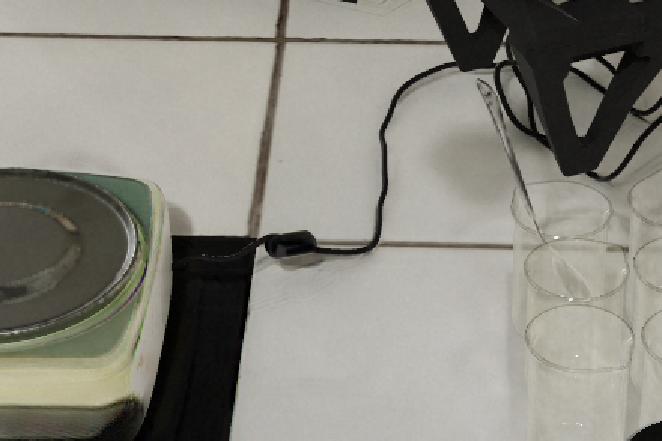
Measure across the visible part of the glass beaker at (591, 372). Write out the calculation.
Physical size ≈ 4.5 cm
Opposite edges: (528, 372), (628, 372)
Apparent size = 628 − 528 = 100 px
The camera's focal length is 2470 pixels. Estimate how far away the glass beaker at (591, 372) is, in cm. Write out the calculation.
Distance = focal length × physical size / apparent size = 2470 × 4.5 / 100 = 111.2 cm
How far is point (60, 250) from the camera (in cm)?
117.2
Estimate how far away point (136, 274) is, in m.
1.166
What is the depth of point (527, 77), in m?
0.914
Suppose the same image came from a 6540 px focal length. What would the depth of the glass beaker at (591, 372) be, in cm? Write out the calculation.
Distance = focal length × physical size / apparent size = 6540 × 4.5 / 100 = 294.3 cm
